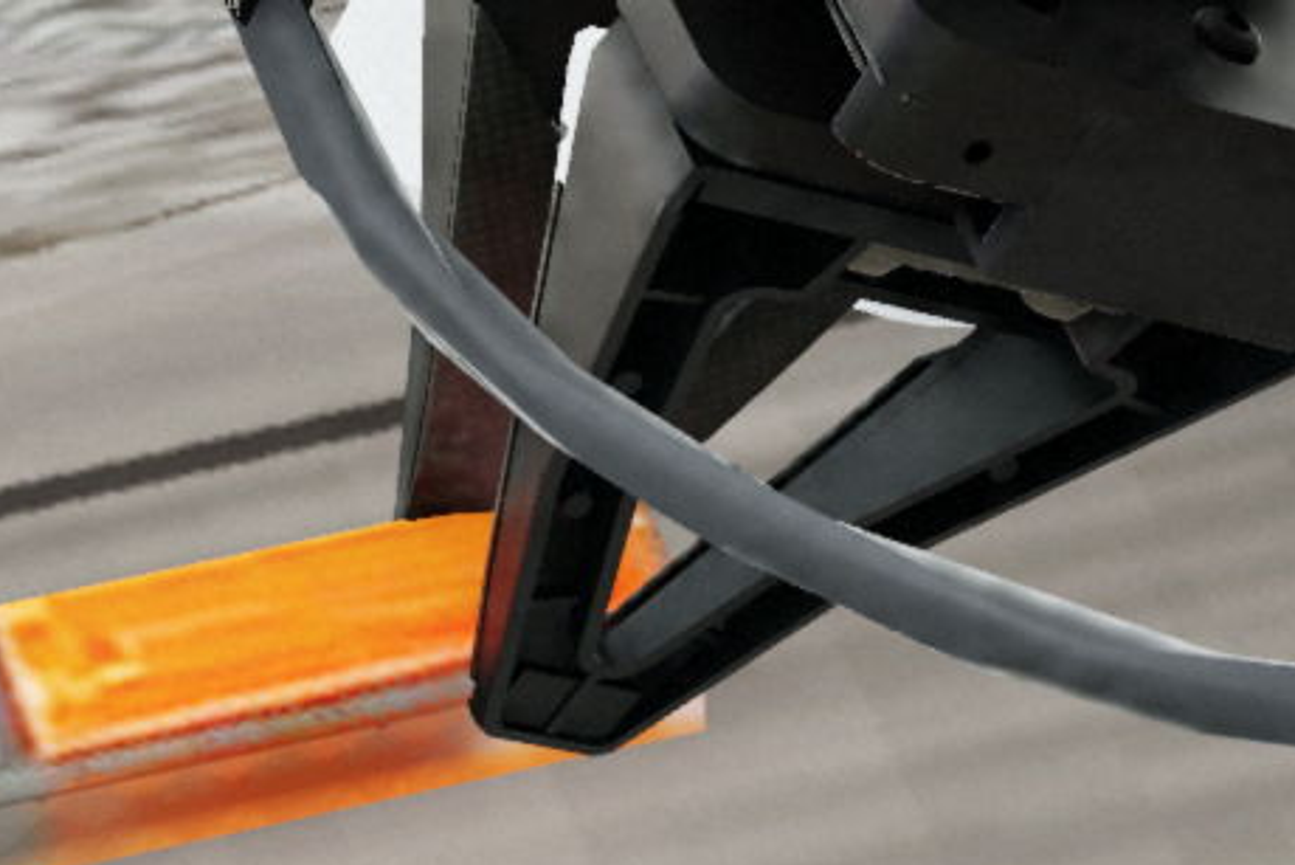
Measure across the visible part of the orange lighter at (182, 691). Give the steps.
True span ~ 2.5 cm
Edge pixels: (156, 572), (214, 836)
Span in pixels = sqrt((214 - 156)**2 + (836 - 572)**2) = 270 px
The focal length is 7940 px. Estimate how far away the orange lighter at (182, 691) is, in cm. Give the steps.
Distance from the camera = focal length * true span / span in pixels = 7940 * 2.5 / 270 = 73.5 cm
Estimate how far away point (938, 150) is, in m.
0.612
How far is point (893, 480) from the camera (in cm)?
68.1
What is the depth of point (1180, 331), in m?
0.669
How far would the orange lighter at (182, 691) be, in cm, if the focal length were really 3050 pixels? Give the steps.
Distance from the camera = focal length * true span / span in pixels = 3050 * 2.5 / 270 = 28.2 cm
